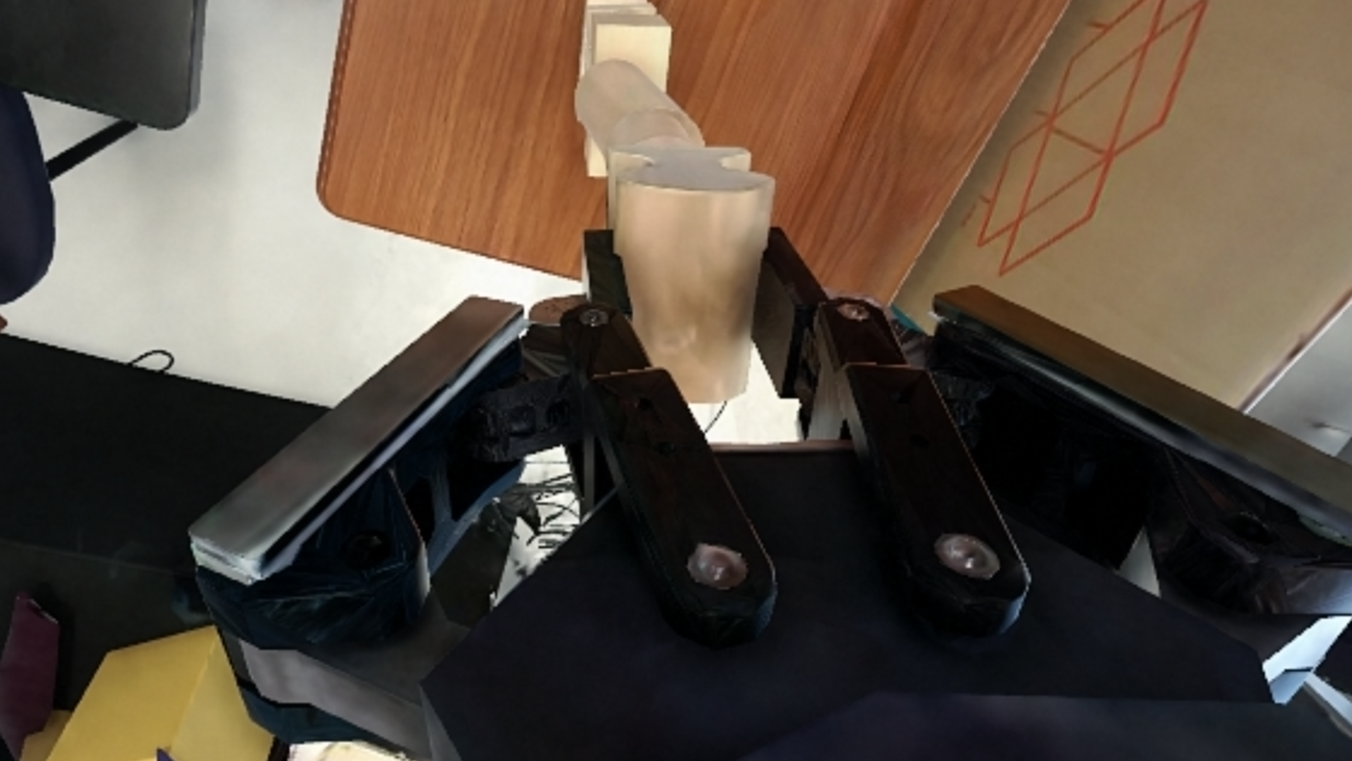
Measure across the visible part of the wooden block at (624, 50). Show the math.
True size ≈ 3.1 cm
Opposite edges: (589, 48), (668, 54)
Apparent size = √((668 − 589)² + (54 − 48)²) = 79 px
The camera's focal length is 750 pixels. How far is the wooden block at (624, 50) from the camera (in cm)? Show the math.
Depth = focal length × true size ÷ apparent size = 750 × 3.1 ÷ 79 = 29.4 cm
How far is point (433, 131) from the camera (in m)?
0.392
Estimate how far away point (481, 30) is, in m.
0.368
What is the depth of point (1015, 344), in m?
0.113
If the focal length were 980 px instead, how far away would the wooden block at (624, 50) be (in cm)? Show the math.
Depth = focal length × true size ÷ apparent size = 980 × 3.1 ÷ 79 = 38.5 cm
